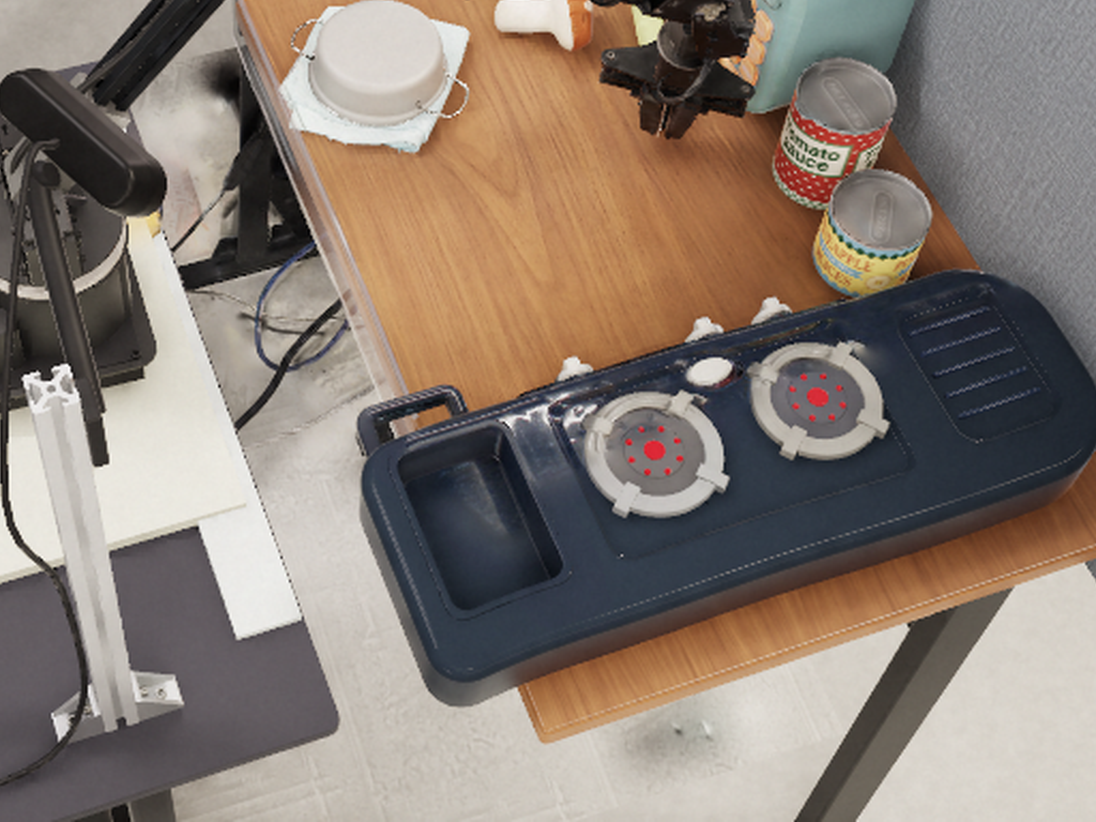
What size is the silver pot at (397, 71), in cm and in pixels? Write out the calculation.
Physical size ≈ 9.6 cm
Opposite edges: (315, 98), (442, 41)
Apparent size = √((442 - 315)² + (98 - 41)²) = 139 px
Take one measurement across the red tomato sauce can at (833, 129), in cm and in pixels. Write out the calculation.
Physical size ≈ 10.4 cm
Opposite edges: (808, 207), (857, 60)
Apparent size = √((857 - 808)² + (207 - 60)²) = 155 px
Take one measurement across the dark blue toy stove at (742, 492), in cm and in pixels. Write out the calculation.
Physical size ≈ 17.2 cm
Opposite edges: (688, 336), (777, 594)
Apparent size = √((777 - 688)² + (594 - 336)²) = 273 px
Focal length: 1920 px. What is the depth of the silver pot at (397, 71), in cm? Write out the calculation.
Depth = focal length × physical size / apparent size = 1920 × 9.6 / 139 = 132.6 cm
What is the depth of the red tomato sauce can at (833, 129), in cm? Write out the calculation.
Depth = focal length × physical size / apparent size = 1920 × 10.4 / 155 = 128.8 cm
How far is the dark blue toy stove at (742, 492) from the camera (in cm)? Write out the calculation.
Depth = focal length × physical size / apparent size = 1920 × 17.2 / 273 = 121.0 cm
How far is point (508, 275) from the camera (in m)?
1.27
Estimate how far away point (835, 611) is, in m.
1.15
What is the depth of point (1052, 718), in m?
1.85
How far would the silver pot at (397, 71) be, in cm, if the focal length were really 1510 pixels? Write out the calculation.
Depth = focal length × physical size / apparent size = 1510 × 9.6 / 139 = 104.3 cm
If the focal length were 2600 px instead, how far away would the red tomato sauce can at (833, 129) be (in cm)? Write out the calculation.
Depth = focal length × physical size / apparent size = 2600 × 10.4 / 155 = 174.5 cm
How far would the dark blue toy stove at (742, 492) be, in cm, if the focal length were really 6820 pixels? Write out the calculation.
Depth = focal length × physical size / apparent size = 6820 × 17.2 / 273 = 429.7 cm
